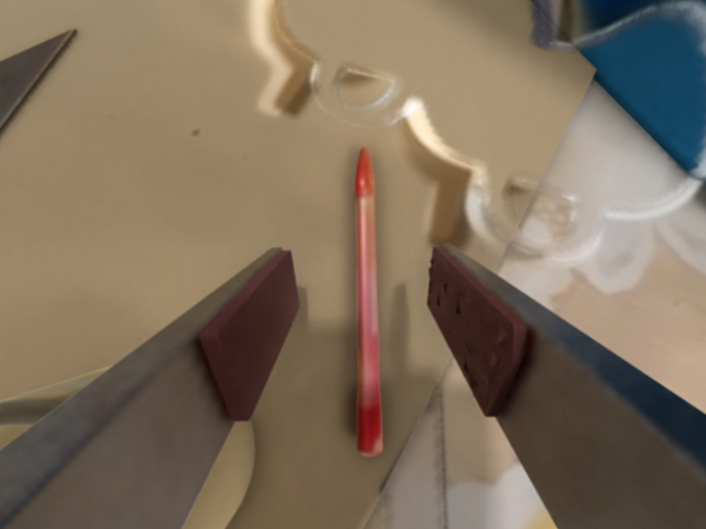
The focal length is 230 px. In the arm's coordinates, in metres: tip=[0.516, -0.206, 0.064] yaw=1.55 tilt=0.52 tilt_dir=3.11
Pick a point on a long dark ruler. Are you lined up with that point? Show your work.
Long dark ruler: pixel (3, 81)
Spot straight below the gripper: (360, 285)
Offset right in the picture ≈ -0.198 m
Offset up in the picture ≈ 0.119 m
Picture right, in the arm's axes = (cos(yaw), sin(yaw)) = (cos(1.55), sin(1.55)) = (0.021, 1.000)
Picture up, in the arm's axes = (-sin(yaw), cos(yaw)) = (-1.000, 0.021)
Move = offset right * picture right + offset up * picture up = -0.198 * (0.021, 1.000) + 0.119 * (-1.000, 0.021) = (-0.123, -0.196) m
Goal = tip + move = (0.516, -0.206) + (-0.123, -0.196) = (0.393, -0.402) m
Length of the move = sqrt((-0.123)^2 + (-0.196)^2) = 0.231 m
Lined up (within 0.02 m)? 0.231 >= 0.02, so no
